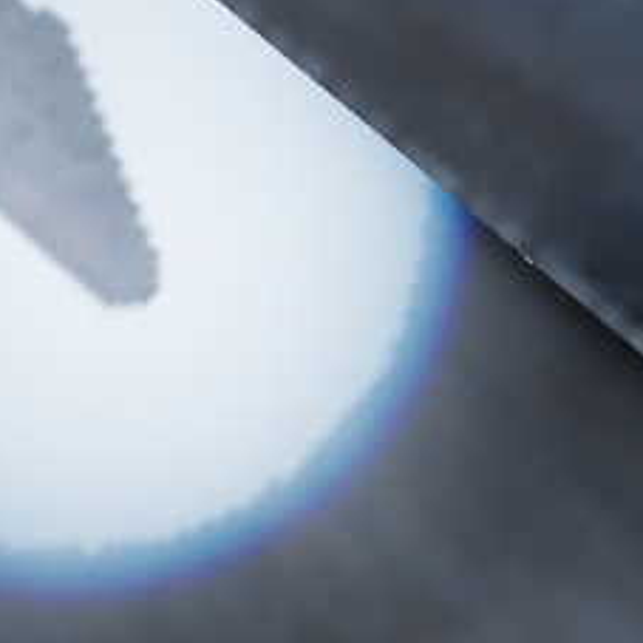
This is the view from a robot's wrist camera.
If I'm looking through this camera, how far away is the point at column 383, row 148?
A) 2.3in
B) 4.4in
C) 8.6in
C
What distance separates the point at column 344, row 52 from the point at column 304, row 338?
A) 6.6in
B) 2.3in
C) 3.9in
B
please estimate depth for the point at column 304, row 338
A) 29.6in
B) 8.4in
C) 55.8in
D) 15.7in
B
So how far away from us is the point at column 259, row 505 in this picture?
A) 8.1in
B) 4.1in
A
For this image, is the point at column 344, row 52 less than 5in away from the camera?
A) No
B) Yes
A
Tell me the distance between the point at column 259, row 579 and the point at column 383, row 148.
A) 3.8in
B) 2.3in
A
